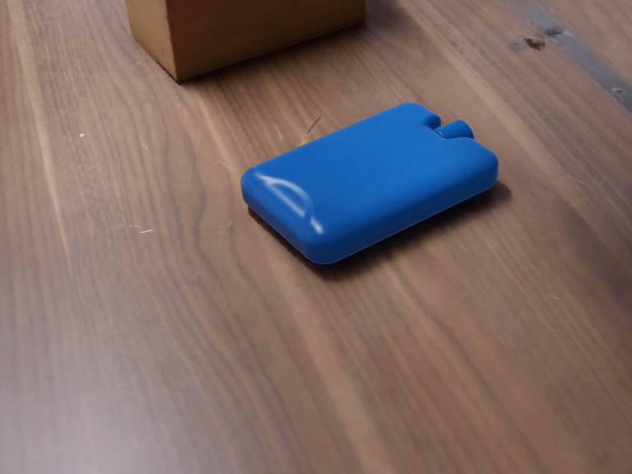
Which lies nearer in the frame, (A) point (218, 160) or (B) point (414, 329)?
(B) point (414, 329)

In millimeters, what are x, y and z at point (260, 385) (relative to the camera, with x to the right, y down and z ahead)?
(-27, 72, 565)

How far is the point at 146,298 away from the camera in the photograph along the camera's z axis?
0.622m

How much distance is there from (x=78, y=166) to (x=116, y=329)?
6.28 inches

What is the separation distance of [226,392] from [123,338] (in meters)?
0.070

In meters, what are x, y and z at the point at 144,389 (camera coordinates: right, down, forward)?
(-0.084, 0.075, 0.568)

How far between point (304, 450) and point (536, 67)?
365mm

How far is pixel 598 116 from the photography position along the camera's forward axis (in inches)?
28.86

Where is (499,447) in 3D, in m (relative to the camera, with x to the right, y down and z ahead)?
(0.083, 0.095, 0.524)

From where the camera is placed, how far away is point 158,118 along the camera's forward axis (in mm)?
765

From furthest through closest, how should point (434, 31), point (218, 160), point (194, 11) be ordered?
point (434, 31), point (194, 11), point (218, 160)

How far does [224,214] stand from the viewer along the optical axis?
2.220ft

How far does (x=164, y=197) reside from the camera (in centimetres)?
69.4

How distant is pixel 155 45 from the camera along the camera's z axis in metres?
0.810

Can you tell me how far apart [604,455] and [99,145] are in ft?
1.259

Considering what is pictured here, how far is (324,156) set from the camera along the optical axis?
26.41 inches

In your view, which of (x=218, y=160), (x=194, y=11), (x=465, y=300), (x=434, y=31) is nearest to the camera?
(x=465, y=300)

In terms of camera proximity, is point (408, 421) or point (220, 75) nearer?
point (408, 421)

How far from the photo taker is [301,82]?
2.590ft

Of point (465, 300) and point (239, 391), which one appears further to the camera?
point (465, 300)

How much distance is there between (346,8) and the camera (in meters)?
0.836

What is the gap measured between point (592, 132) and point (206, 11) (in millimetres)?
265

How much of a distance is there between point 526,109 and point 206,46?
22.0 centimetres
